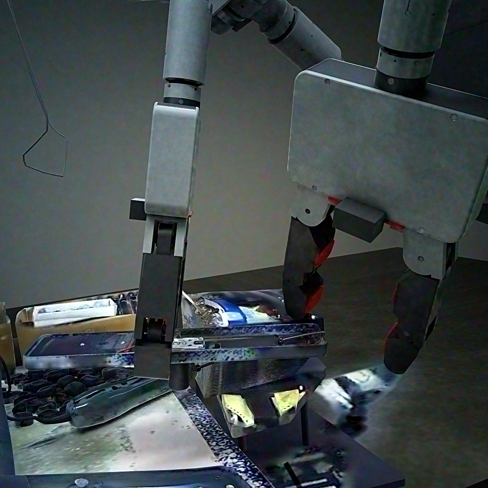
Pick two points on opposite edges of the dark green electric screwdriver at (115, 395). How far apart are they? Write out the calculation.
Actual size ≈ 5.1 cm
Edges: (109, 381), (123, 413)
Apparent size = √((123 − 109)² + (413 − 381)²) = 35 px
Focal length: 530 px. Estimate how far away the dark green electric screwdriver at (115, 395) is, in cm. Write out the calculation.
Depth = focal length × actual size / apparent size = 530 × 5.1 / 35 = 77.2 cm
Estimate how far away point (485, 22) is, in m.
0.602
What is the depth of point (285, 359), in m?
1.372
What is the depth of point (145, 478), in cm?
55.8
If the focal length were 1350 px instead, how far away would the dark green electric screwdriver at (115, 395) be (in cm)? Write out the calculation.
Depth = focal length × actual size / apparent size = 1350 × 5.1 / 35 = 196.7 cm
